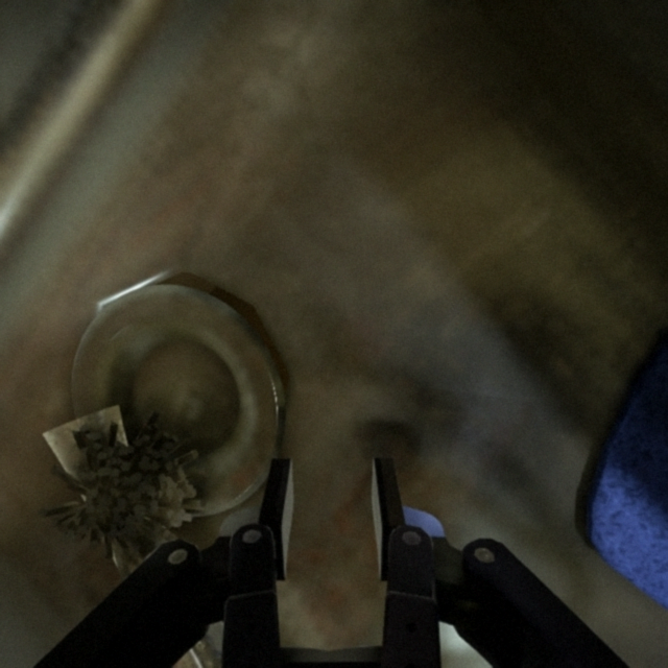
distance from camera to pixel <287, 498>: 15.1 centimetres
pixel <421, 372> depth estimate: 18.3 centimetres
camera range to pixel <321, 340>: 19.1 centimetres
distance to pixel <162, 147> minus distance to pixel <591, 326>: 2.8 centimetres
est. distance pixel <343, 305> to pixel <287, 498>: 7.9 centimetres
distance from camera to pixel <135, 519>: 17.7 centimetres
pixel <343, 305> depth: 18.7 centimetres
pixel <321, 340> → pixel <162, 147> length: 10.9 centimetres
